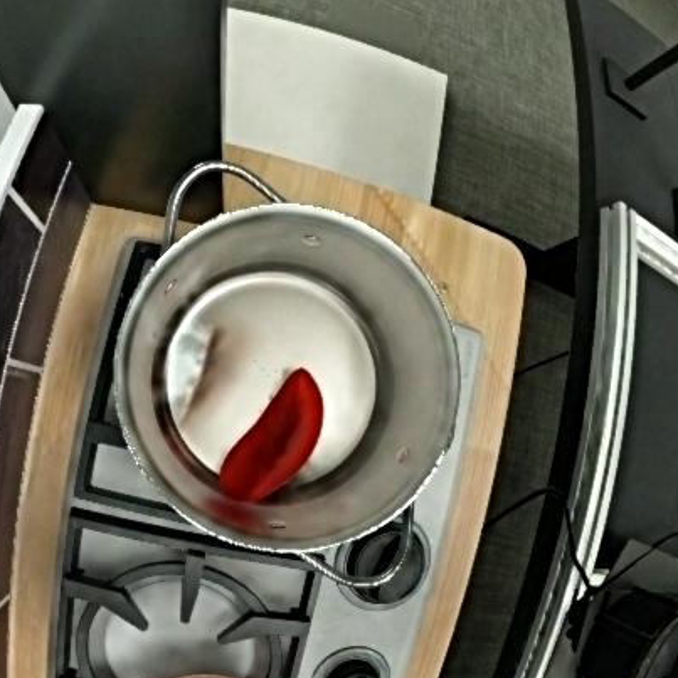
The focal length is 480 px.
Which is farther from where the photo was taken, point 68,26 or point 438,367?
point 438,367

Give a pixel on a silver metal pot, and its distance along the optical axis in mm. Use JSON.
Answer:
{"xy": [369, 376], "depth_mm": 238}

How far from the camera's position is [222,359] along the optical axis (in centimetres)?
22.0

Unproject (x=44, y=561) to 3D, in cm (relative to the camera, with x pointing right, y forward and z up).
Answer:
(-16.3, 21.0, -11.7)

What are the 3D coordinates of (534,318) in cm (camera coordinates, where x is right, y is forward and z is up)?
(44.2, 104.2, 5.8)

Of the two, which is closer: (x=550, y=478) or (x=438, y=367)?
(x=438, y=367)

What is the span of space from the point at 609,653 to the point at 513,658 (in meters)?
0.082

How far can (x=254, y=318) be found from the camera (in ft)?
0.745

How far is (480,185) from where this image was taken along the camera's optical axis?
105.7 centimetres

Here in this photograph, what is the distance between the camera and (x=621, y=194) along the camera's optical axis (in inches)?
15.92

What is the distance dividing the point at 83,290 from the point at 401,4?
50.47 inches

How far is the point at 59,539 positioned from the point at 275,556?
11.7 cm

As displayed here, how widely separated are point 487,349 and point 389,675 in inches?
8.37

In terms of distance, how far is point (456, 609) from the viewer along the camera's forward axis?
0.271 m

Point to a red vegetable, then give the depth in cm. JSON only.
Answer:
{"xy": [288, 438], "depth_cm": 20.5}

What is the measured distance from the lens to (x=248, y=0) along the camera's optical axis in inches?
38.74

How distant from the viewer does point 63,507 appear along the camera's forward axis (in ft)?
0.698

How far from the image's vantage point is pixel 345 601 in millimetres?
240

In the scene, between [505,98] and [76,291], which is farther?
[505,98]
